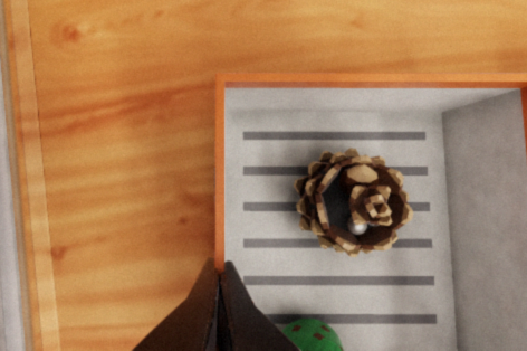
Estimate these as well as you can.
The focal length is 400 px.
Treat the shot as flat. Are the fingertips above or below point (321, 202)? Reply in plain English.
The fingertips appear below point (321, 202) in the shot.
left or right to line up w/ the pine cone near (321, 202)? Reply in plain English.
Right, I think.
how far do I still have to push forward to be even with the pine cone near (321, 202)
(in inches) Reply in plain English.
Around 0.9 in forward.
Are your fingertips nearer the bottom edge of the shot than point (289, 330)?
No.
